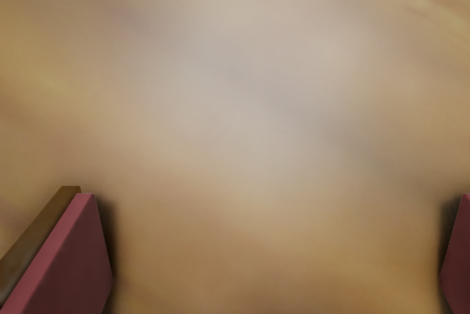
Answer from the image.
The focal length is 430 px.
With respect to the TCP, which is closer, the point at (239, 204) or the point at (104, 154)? The fingertips lie closer to one of the point at (239, 204) and the point at (104, 154): the point at (239, 204).
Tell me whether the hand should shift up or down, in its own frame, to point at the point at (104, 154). To aim directly at the point at (104, 154), the end effector must shift, in its own frame, up.
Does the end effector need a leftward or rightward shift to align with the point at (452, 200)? From the hand's current position, the point at (452, 200) is to the right.
